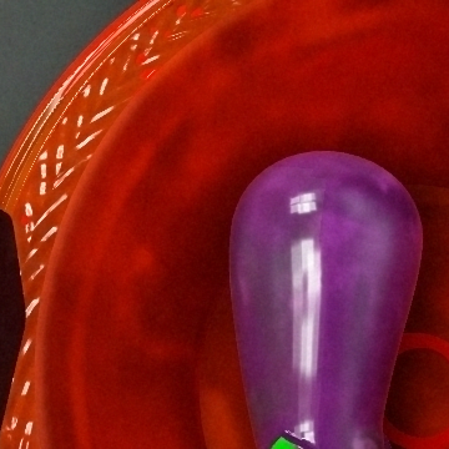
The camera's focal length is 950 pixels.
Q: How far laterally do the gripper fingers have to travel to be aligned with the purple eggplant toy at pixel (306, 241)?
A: 0.011 m right
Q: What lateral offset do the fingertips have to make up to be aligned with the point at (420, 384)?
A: 0.039 m right
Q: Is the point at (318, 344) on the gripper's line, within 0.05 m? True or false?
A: false
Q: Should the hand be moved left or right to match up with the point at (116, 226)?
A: left
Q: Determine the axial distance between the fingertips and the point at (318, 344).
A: 0.064 m
